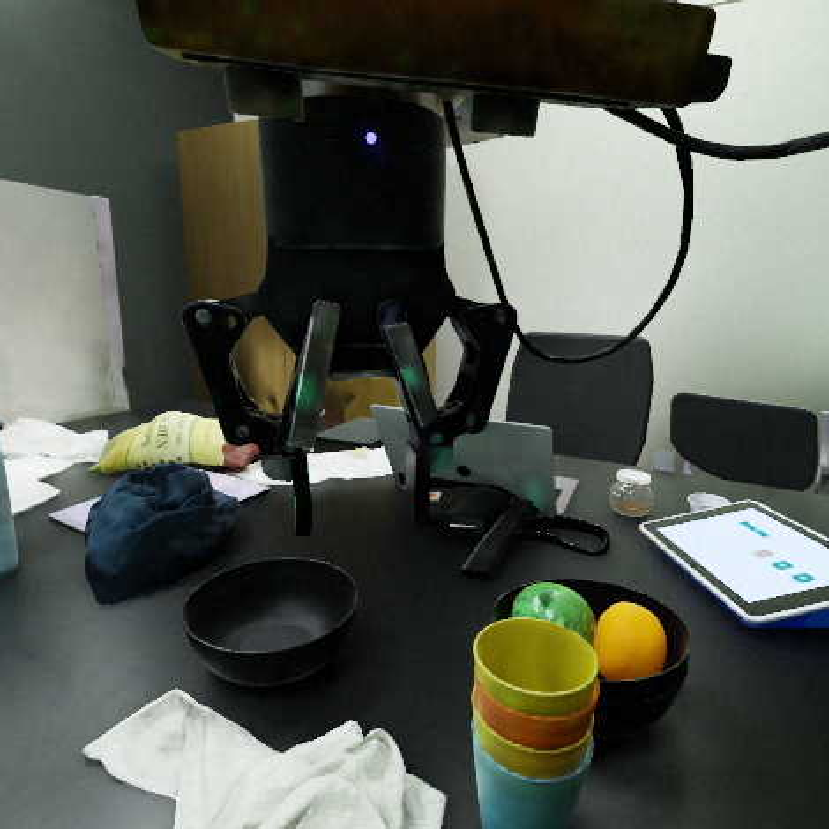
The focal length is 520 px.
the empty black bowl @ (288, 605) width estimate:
0.17 meters
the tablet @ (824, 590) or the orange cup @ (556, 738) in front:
the orange cup
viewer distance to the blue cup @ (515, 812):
0.32 meters
